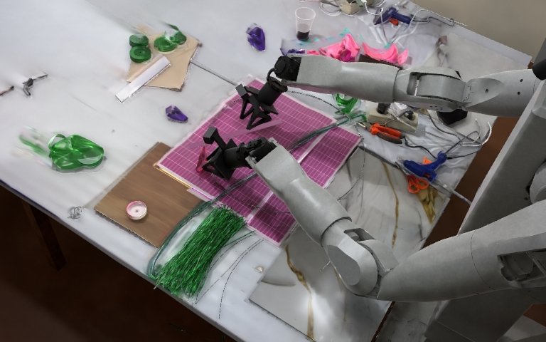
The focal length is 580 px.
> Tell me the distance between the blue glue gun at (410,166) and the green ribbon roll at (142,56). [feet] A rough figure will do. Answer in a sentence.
distance from the blue glue gun at (410,166) to the green ribbon roll at (142,56) is roughly 3 ft
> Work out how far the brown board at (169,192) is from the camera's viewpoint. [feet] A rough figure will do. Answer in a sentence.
The camera is separated from the brown board at (169,192) by 5 ft.
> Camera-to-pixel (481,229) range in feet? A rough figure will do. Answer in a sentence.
From the viewpoint of this photo, pixel (481,229) is 3 ft away.
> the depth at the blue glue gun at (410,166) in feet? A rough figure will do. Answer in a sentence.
The image puts the blue glue gun at (410,166) at a depth of 6 ft.
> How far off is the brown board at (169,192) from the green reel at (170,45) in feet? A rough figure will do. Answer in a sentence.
In the real scene, the green reel at (170,45) and the brown board at (169,192) are separated by 2 ft, point to point.
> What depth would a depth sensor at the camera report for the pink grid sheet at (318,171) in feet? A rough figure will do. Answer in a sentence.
The scene depth at the pink grid sheet at (318,171) is 6 ft.
